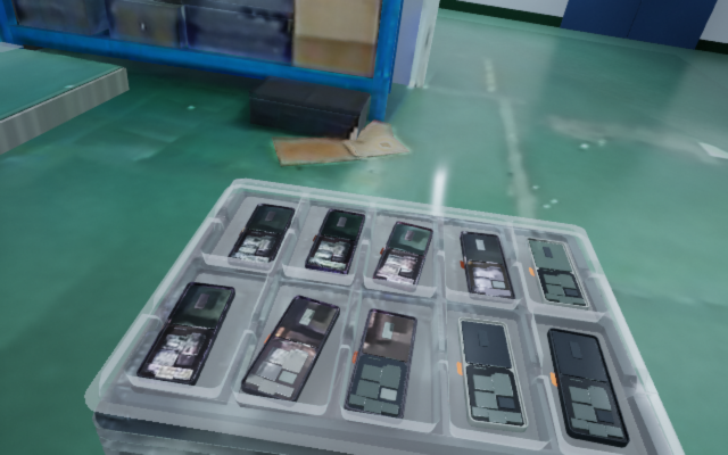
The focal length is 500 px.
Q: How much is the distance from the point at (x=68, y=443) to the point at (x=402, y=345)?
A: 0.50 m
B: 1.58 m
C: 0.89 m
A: C
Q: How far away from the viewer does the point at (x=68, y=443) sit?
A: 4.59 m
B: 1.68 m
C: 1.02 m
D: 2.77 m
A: C
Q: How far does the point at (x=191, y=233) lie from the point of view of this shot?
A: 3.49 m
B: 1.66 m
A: B
